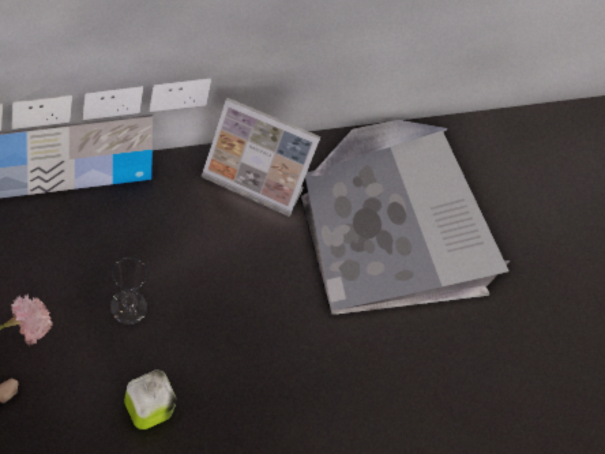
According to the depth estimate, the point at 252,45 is 11.0 feet from the camera.
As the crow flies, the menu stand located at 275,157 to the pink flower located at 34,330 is 1.5 feet.
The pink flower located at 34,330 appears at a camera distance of 10.9 feet.
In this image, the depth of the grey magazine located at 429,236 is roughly 11.8 feet.
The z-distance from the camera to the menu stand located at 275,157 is 11.5 feet.
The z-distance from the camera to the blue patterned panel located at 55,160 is 11.5 feet.
